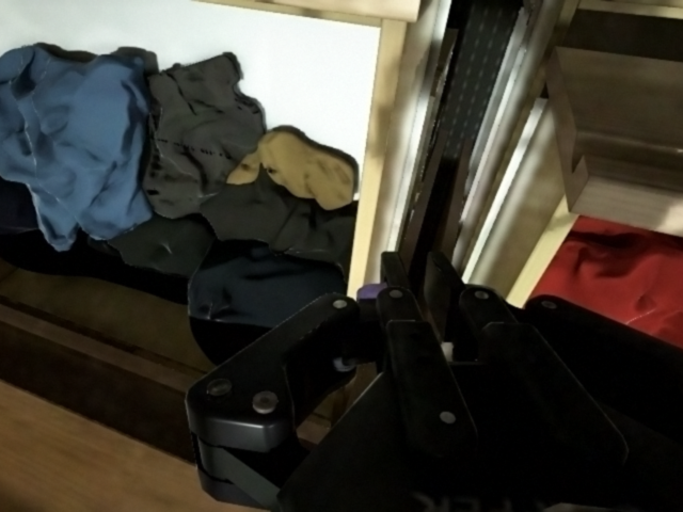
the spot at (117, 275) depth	21.1 in
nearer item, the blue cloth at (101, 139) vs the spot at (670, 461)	the spot at (670, 461)
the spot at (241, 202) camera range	16.6 in
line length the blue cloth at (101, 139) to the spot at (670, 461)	17.8 in
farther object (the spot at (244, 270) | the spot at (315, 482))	the spot at (244, 270)
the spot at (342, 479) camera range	2.6 in
